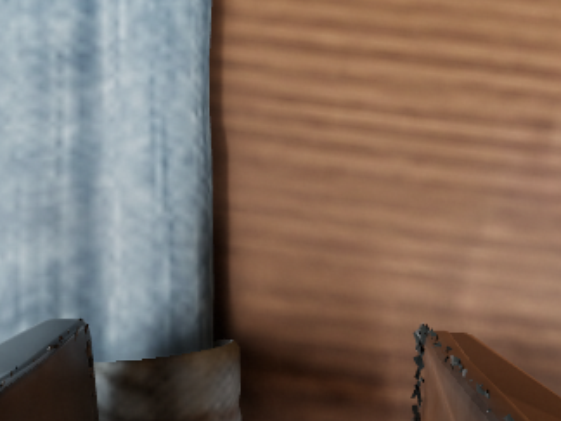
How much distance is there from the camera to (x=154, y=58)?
8.2 centimetres

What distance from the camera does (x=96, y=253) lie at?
82 mm

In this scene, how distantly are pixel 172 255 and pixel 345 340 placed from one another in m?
0.017

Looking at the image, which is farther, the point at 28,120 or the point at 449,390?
the point at 28,120

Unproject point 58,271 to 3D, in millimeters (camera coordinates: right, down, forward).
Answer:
(-18, 5, 81)

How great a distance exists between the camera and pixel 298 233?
86 mm

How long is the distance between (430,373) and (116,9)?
0.038 m

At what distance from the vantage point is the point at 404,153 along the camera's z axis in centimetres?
8.5

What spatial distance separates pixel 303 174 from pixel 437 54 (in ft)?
0.051

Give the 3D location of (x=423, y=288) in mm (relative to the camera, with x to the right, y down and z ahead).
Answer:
(12, 7, 85)

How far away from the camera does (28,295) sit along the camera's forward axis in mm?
81

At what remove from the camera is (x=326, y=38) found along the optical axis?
85 millimetres

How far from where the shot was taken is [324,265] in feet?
0.281

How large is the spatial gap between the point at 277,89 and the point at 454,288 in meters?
0.023

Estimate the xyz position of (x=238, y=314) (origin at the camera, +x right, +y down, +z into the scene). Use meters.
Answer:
(-0.004, 0.009, 0.086)

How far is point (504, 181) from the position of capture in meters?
0.085

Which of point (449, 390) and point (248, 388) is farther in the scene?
point (248, 388)

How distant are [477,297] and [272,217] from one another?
0.019 m

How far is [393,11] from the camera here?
0.084 metres

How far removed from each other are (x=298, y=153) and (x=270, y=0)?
13 millimetres
